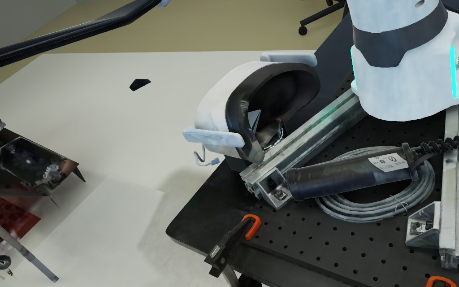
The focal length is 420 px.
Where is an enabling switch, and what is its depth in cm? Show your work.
Location: (403, 163)
Endpoints: (293, 197), (434, 173)
Size in pixels = sqrt((434 - 293)**2 + (197 - 173)**2) = 143 px
Physical size ~ 19.2 cm
Distance from the camera = focal length * physical size / size in pixels = 420 * 19.2 / 143 = 56.4 cm
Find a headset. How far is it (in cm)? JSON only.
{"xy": [245, 97], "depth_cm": 62.9}
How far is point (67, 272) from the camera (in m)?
1.832
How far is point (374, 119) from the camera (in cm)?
69.7
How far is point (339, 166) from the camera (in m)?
0.570
